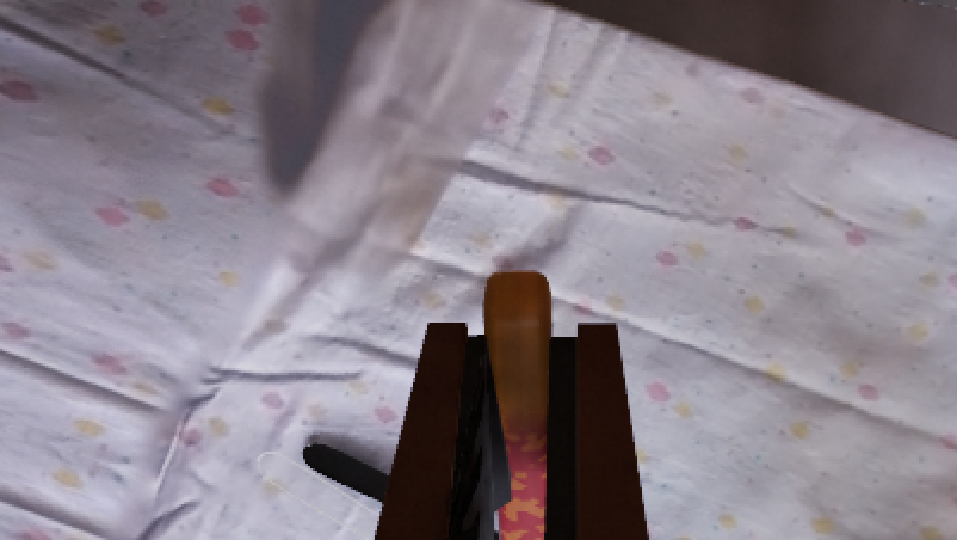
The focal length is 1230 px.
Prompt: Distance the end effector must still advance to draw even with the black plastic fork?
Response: 10.0 in

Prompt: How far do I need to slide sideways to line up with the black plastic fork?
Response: Left: 3.7 in

